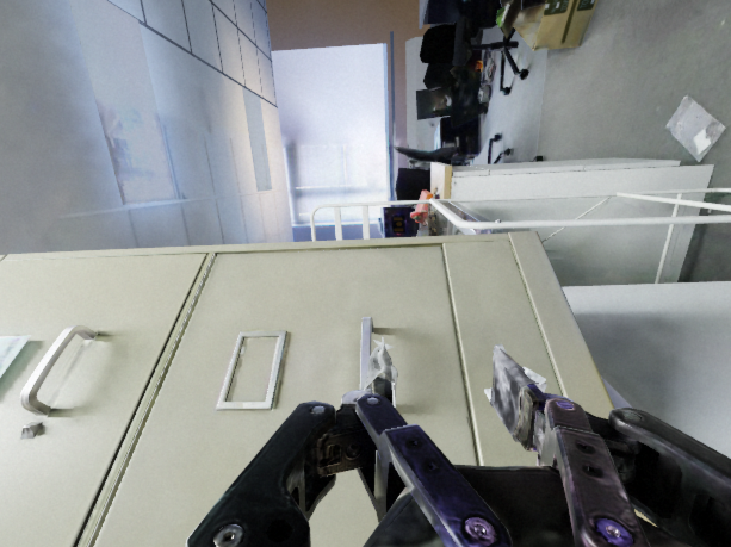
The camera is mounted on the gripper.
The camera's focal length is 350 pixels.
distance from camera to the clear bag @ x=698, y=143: 124.5 cm
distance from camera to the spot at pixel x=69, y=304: 43.0 cm
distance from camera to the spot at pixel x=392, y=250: 46.0 cm
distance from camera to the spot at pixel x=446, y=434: 29.4 cm
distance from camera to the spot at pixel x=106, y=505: 27.5 cm
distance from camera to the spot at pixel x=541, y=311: 36.9 cm
